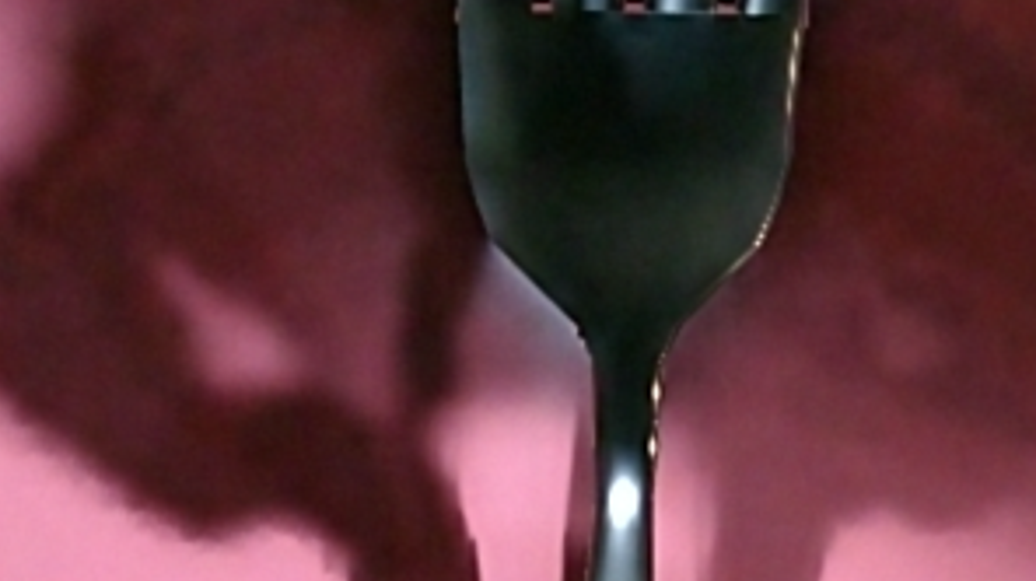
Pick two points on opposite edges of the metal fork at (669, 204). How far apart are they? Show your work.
Actual size ≈ 2.3 cm
Edge pixels: (476, 199), (776, 208)
Apparent size = √((776 − 476)² + (208 − 199)²) = 300 px
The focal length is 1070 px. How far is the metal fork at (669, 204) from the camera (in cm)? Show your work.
Depth = focal length × actual size / apparent size = 1070 × 2.3 / 300 = 8.2 cm
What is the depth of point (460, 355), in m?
0.10
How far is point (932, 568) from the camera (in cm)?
11.9
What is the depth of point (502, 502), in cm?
11.2
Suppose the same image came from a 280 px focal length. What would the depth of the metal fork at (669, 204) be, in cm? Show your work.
Depth = focal length × actual size / apparent size = 280 × 2.3 / 300 = 2.1 cm
